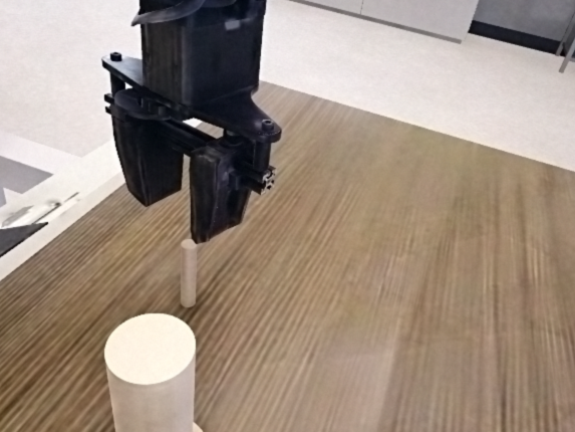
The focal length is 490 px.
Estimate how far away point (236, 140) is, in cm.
20.3
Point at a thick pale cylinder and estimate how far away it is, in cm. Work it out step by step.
Pixel: (162, 393)
Edges: (112, 406), (193, 406)
Size in the image = 193 - 112 = 81 px
Physical size ≈ 2.8 cm
Depth = focal length · physical size / size in the image = 490 · 2.8 / 81 = 16.9 cm
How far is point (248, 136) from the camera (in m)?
0.192
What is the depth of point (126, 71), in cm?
21.9
